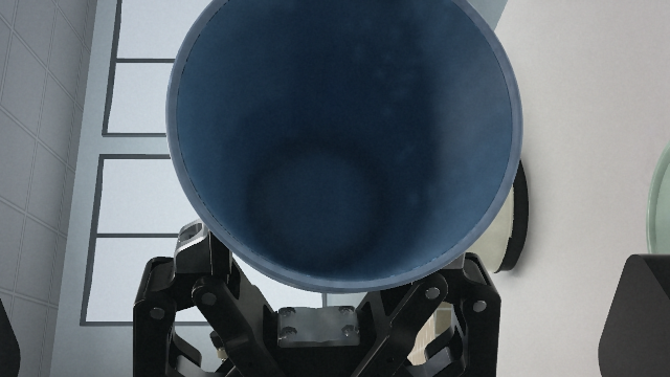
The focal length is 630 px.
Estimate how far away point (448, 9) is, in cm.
14.4
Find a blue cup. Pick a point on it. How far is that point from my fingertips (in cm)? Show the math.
Where the fingertips would meet: at (310, 248), depth ≈ 9.7 cm
Blue cup: at (268, 124), depth ≈ 21.3 cm
Forward = object depth - fingertip depth = 21.3 - 9.7 = 11.6 cm
Right of the fingertips ≈ -1.9 cm
Down from the fingertips ≈ -3.1 cm
Straight-line distance = √(forward² + right² + down²) = √(11.6² + (-1.9)² + (-3.1)²) = 12.2 cm
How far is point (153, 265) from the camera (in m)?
0.233
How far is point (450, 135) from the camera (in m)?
0.174
